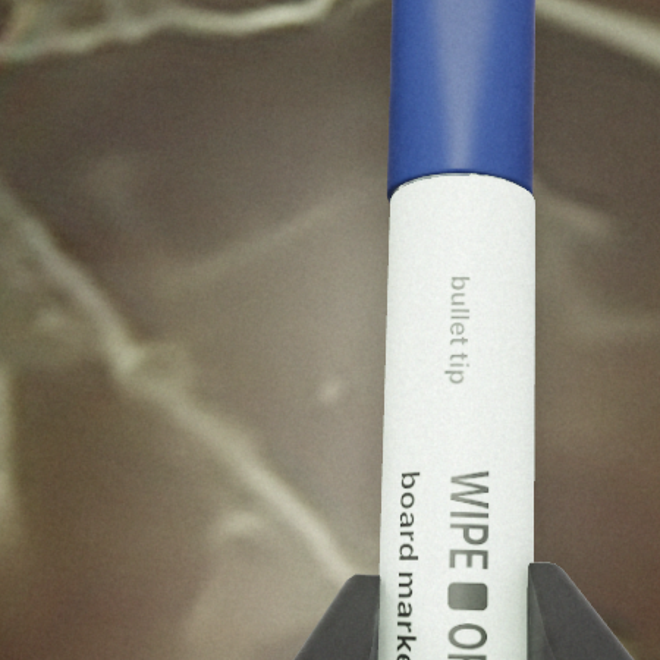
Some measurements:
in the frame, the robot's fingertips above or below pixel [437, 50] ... Below.
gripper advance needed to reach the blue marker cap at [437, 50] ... 3.3 cm.
